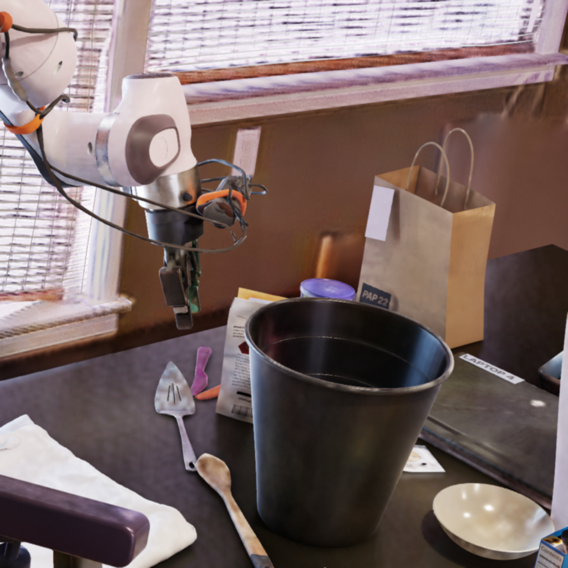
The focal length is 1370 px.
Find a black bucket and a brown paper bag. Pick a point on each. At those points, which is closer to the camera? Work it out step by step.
Black bucket: pixel (365, 364), depth ≈ 196.4 cm
Brown paper bag: pixel (404, 257), depth ≈ 250.5 cm
Depths: 196.4 < 250.5
Closer: black bucket
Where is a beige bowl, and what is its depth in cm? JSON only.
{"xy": [487, 518], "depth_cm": 196.8}
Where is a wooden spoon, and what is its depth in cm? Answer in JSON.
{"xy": [218, 480], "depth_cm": 196.5}
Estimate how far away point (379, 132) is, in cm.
344.5
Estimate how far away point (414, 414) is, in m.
1.772
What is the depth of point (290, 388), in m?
1.739
